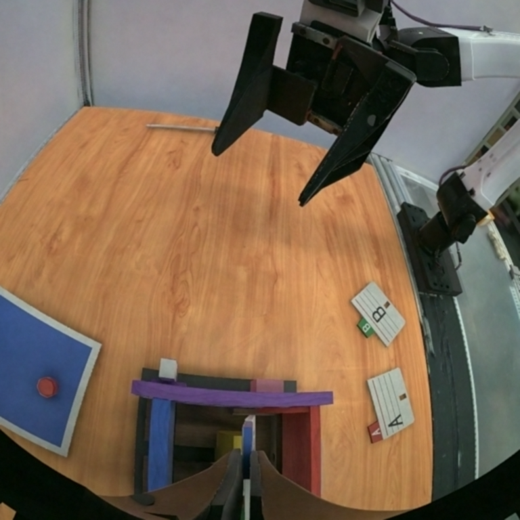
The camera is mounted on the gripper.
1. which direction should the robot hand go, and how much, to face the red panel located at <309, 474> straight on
0.040 meters right; 0.081 meters down
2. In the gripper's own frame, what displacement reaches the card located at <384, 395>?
0.166 meters right; 0.137 meters down; 0.172 meters forward
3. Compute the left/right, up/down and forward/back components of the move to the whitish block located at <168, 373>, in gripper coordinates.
0.062 meters left; 0.026 meters down; 0.084 meters forward
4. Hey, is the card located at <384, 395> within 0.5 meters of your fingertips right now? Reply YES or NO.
YES
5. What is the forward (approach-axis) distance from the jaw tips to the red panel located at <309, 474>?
0.034 meters
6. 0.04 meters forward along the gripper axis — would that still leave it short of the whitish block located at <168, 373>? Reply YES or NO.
YES
